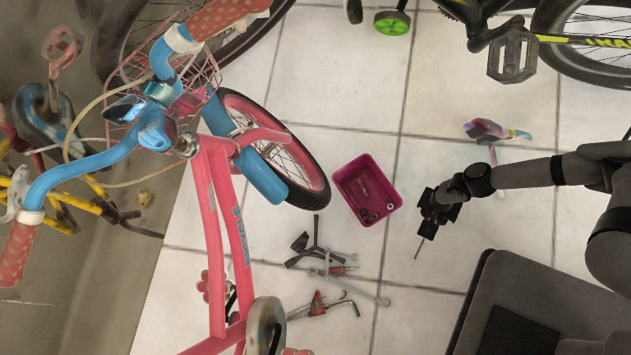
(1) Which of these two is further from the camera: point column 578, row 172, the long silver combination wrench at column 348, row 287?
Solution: The long silver combination wrench at column 348, row 287
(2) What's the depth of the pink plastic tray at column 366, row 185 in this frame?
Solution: 136.8 centimeters
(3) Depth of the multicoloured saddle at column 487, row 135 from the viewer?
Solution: 127.3 centimeters
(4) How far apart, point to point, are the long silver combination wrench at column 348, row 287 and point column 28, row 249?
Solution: 81.6 centimeters
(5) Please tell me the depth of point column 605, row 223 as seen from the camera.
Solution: 66.2 centimeters
